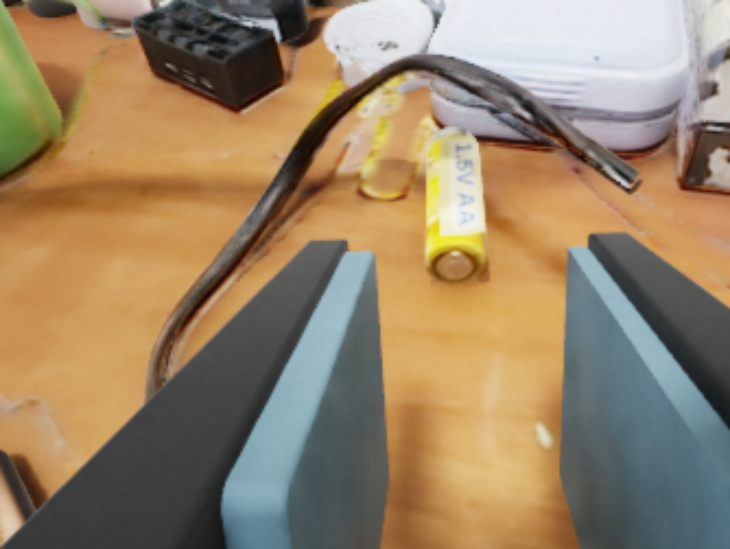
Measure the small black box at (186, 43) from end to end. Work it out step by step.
True span ≈ 5.4 cm
Endpoints: (131, 22), (286, 83)
Span in the image = √((286 - 131)² + (83 - 22)²) = 167 px
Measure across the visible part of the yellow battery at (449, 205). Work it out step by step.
True span ≈ 1.3 cm
Endpoints: (426, 205), (483, 205)
Span in the image = 483 - 426 = 57 px
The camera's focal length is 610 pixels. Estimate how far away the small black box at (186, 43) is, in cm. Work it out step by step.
Distance from the camera = focal length × true span / span in the image = 610 × 5.4 / 167 = 19.7 cm
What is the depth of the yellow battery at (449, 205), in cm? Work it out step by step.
Distance from the camera = focal length × true span / span in the image = 610 × 1.3 / 57 = 13.9 cm
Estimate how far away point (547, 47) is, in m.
0.16
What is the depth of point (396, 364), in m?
0.13
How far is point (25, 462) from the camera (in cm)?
11.4
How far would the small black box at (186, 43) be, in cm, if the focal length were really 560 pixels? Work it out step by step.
Distance from the camera = focal length × true span / span in the image = 560 × 5.4 / 167 = 18.1 cm
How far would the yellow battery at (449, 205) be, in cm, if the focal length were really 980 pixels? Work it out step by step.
Distance from the camera = focal length × true span / span in the image = 980 × 1.3 / 57 = 22.4 cm
